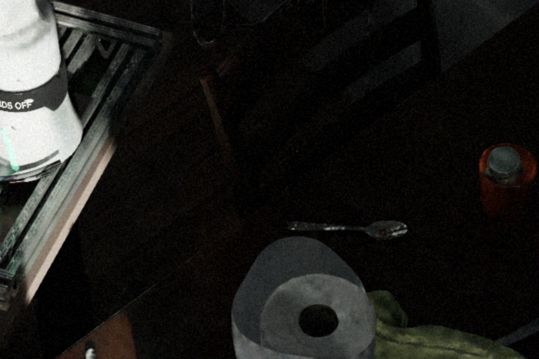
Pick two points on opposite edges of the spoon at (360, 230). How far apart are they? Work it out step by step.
Physical size ≈ 15.9 cm
Edge pixels: (287, 230), (407, 230)
Apparent size = 407 - 287 = 120 px
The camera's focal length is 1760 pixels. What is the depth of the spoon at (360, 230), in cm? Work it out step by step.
Depth = focal length · physical size / apparent size = 1760 · 15.9 / 120 = 233.2 cm
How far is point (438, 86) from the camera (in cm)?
250.6
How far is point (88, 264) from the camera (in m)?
3.259
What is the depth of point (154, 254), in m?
3.275
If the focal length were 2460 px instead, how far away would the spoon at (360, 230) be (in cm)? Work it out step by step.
Depth = focal length · physical size / apparent size = 2460 · 15.9 / 120 = 325.9 cm
